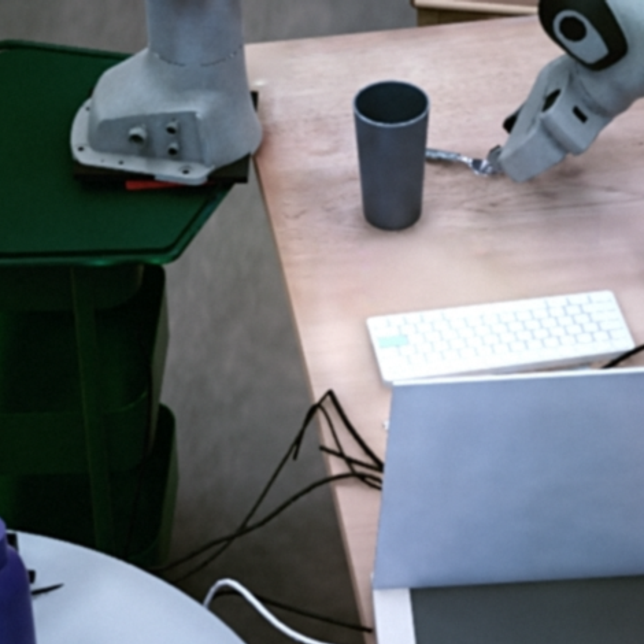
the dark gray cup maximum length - 0.2m.
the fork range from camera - 3.6m.
